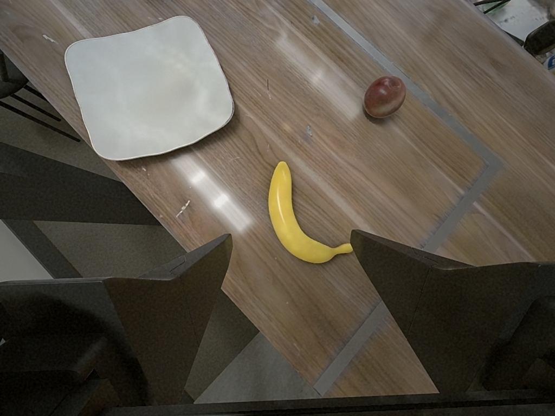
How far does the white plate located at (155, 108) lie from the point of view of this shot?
26cm.

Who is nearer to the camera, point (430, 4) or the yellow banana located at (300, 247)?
The yellow banana located at (300, 247).

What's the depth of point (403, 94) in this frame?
25cm.

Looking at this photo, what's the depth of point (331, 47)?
31cm.

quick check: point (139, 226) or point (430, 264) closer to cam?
Point (430, 264).

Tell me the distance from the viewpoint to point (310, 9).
31cm.

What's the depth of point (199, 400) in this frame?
94cm.

